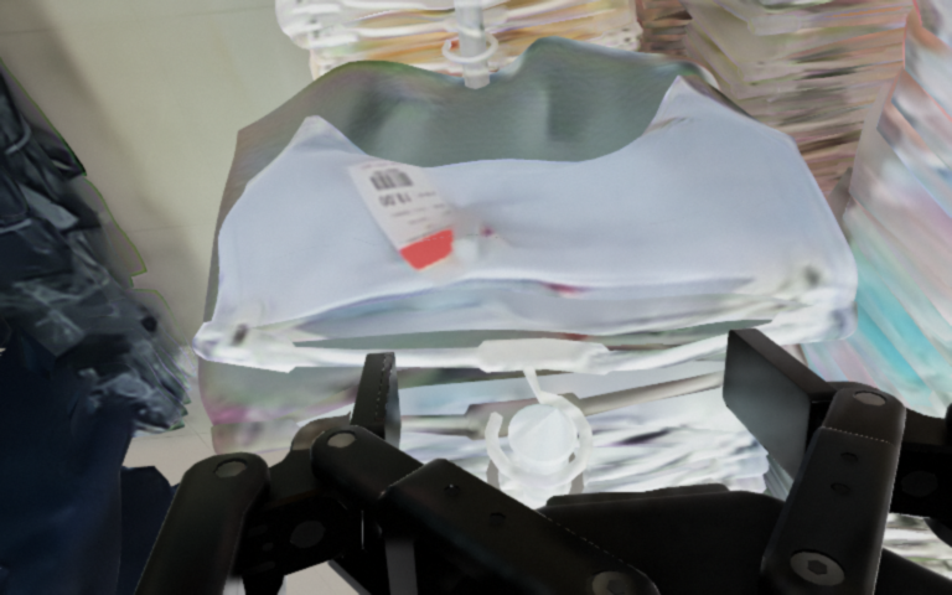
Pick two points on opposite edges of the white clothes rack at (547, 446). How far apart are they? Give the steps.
Physical span ≈ 2.6 cm
Edge pixels: (542, 404), (542, 474)
Span in pixels = 474 - 404 = 70 px
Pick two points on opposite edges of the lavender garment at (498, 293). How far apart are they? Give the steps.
Physical span ≈ 29.3 cm
Edge pixels: (201, 326), (852, 255)
Span in pixels = sqrt((852 - 201)^2 + (326 - 255)^2) = 655 px
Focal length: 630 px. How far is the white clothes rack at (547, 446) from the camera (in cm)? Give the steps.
Depth = focal length * physical span / span in pixels = 630 * 2.6 / 70 = 23.4 cm
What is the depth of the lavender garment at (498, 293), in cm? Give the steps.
Depth = focal length * physical span / span in pixels = 630 * 29.3 / 655 = 28.2 cm
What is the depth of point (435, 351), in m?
0.275
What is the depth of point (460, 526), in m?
0.085
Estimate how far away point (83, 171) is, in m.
1.660
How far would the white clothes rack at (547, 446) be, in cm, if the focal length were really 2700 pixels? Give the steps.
Depth = focal length * physical span / span in pixels = 2700 * 2.6 / 70 = 100.3 cm
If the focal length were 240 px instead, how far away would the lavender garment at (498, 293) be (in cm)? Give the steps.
Depth = focal length * physical span / span in pixels = 240 * 29.3 / 655 = 10.7 cm
